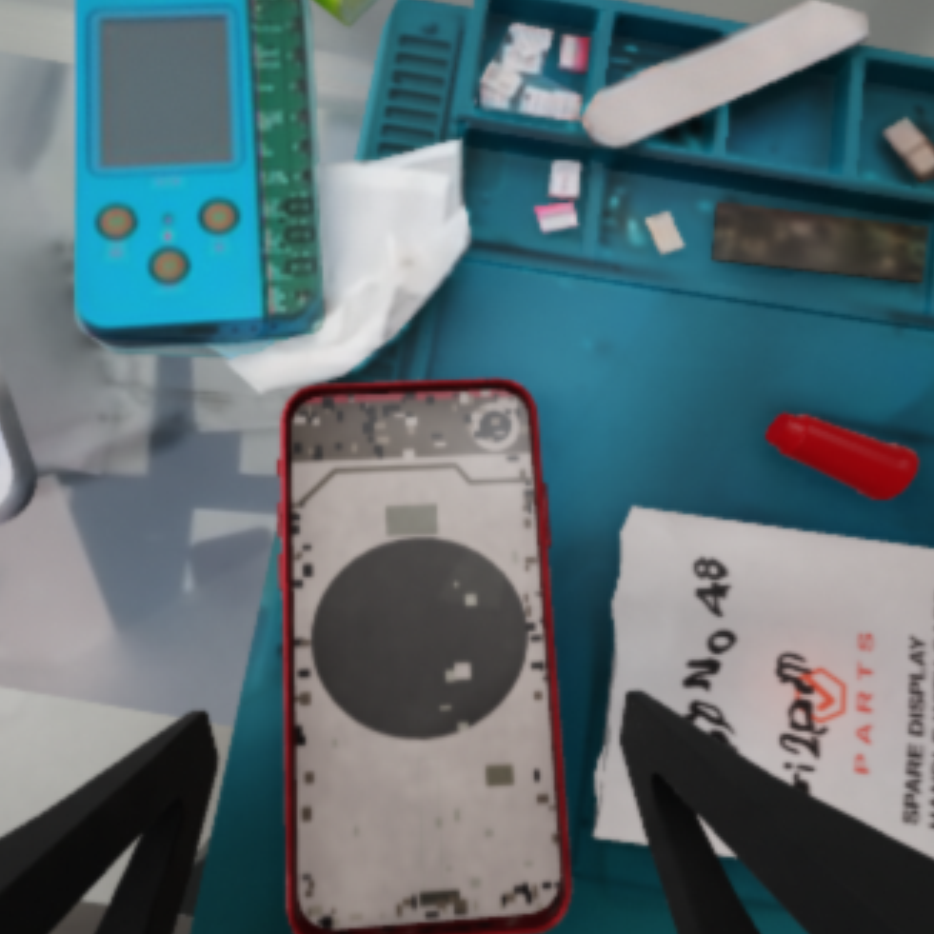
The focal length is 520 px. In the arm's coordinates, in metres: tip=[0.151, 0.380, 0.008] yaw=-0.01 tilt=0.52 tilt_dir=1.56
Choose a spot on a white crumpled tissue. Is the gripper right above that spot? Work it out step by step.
White crumpled tissue: pixel (412, 198)
Where the gripper would land: (422, 684)
Gap right in the picture ≈ 0.002 m
Gap up in the picture ≈ 0.137 m
Picture right, in the arm's axes = (cos(yaw), sin(yaw)) = (cos(-0.01), sin(-0.01)) = (1.000, -0.010)
Picture up, in the arm's axes = (-sin(yaw), cos(yaw)) = (0.010, 1.000)
Move = gap right × picture right + gap up × picture up = 0.002 × (1.000, -0.010) + 0.137 × (0.010, 1.000) = (0.003, 0.137) m
New position = tip + move = (0.151, 0.380) + (0.003, 0.137) = (0.154, 0.517) m
Distance to move = √(0.003² + 0.137²) = 0.137 m
Lined up (within 0.02 m)? 0.137 ≥ 0.02, so no
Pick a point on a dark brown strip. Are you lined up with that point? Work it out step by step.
Dark brown strip: pixel (872, 255)
Where the gripper would land: (422, 684)
Gap right in the picture ≈ 0.143 m
Gap up in the picture ≈ 0.122 m
Picture right, in the arm's axes = (cos(yaw), sin(yaw)) = (cos(-0.01), sin(-0.01)) = (1.000, -0.010)
Picture up, in the arm's axes = (-sin(yaw), cos(yaw)) = (0.010, 1.000)
Move = gap right × picture right + gap up × picture up = 0.143 × (1.000, -0.010) + 0.122 × (0.010, 1.000) = (0.144, 0.121) m
New position = tip + move = (0.151, 0.380) + (0.144, 0.121) = (0.295, 0.501) m
Distance to move = √(0.144² + 0.121²) = 0.188 m
Lined up (within 0.02 m)? 0.188 ≥ 0.02, so no
